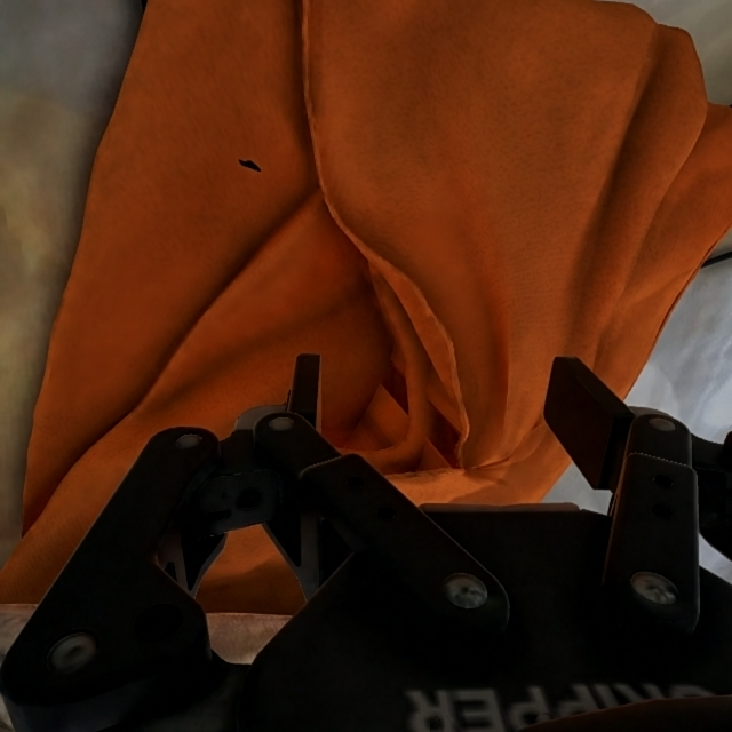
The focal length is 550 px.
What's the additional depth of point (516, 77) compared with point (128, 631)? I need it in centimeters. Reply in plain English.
That's about 12.0 cm.
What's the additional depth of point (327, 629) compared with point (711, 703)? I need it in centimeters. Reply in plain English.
That's about 3.4 cm.
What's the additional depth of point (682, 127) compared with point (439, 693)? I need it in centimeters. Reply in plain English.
That's about 14.3 cm.
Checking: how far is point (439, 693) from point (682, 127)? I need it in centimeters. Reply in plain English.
About 22.3 cm, straight-line.
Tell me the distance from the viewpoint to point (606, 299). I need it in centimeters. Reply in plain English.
24.6 cm, roughly.
